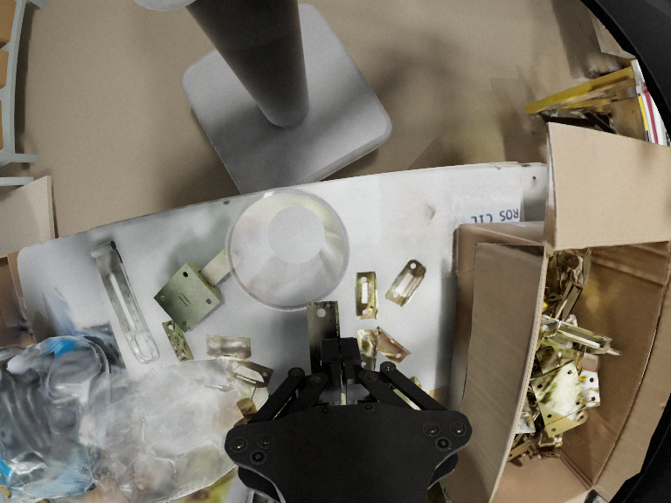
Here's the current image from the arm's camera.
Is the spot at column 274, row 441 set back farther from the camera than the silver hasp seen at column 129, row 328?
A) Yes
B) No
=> B
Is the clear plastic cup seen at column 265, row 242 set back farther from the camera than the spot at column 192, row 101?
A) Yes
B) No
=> B
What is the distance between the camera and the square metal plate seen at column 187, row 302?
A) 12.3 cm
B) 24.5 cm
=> B
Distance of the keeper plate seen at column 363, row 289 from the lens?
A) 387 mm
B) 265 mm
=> B
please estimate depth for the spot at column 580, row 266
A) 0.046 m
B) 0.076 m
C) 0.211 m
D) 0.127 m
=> C
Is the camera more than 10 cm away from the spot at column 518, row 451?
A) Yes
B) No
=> A
